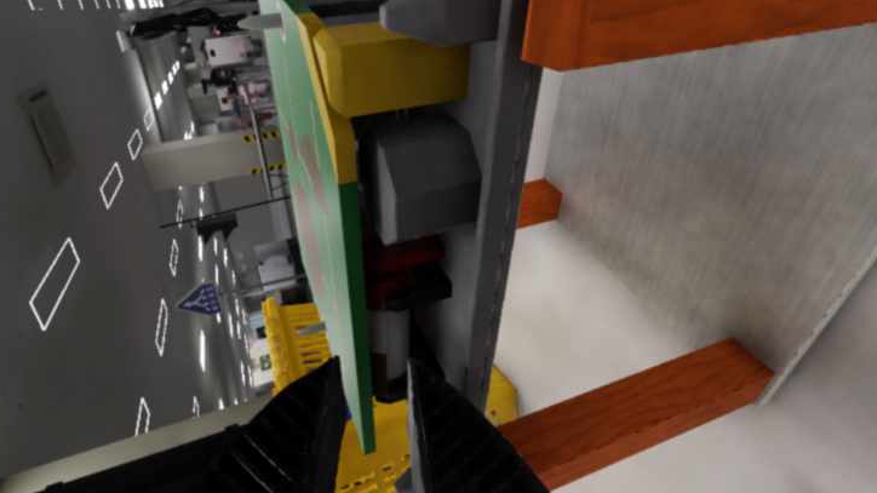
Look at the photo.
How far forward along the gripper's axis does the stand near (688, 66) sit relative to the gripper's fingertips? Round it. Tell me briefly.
About 11 cm, forward only.

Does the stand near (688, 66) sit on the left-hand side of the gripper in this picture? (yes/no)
No.

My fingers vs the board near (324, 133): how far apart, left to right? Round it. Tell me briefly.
1 cm to the left, roughly.

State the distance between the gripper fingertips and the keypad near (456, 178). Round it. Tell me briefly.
The fingertips are 6 cm from the keypad near (456, 178).

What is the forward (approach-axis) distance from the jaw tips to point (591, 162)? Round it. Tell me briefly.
Looks like 14 cm.

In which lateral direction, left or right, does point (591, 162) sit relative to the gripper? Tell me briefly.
My answer: right.

